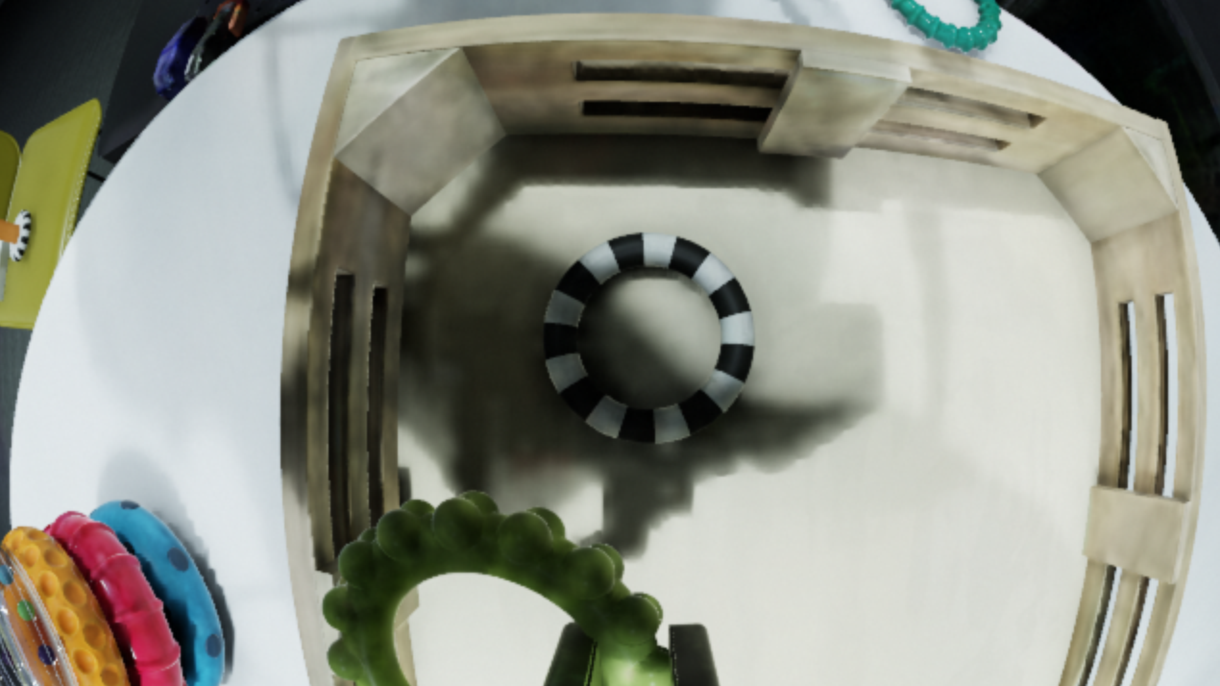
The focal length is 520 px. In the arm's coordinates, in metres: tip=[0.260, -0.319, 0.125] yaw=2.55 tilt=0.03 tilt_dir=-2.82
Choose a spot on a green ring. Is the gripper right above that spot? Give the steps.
Green ring: at (984, 35)
Where the gripper would land: (634, 557)
Error right in the image: about 0.145 m
Error up in the image: about 0.191 m
Image right, in the arm's axes = (cos(yaw), sin(yaw)) = (cos(2.55), sin(2.55)) = (-0.830, 0.558)
Image up, in the arm's axes = (-sin(yaw), cos(yaw)) = (-0.558, -0.830)
Move = error right * image right + error up * image up = 0.145 * (-0.830, 0.558) + 0.191 * (-0.558, -0.830) = (-0.227, -0.078) m
New position = tip + move = (0.260, -0.319) + (-0.227, -0.078) = (0.033, -0.397) m
Distance to move = sqrt((-0.227)^2 + (-0.078)^2) = 0.240 m
Lined up (within 0.02 m)? 0.240 >= 0.02, so no
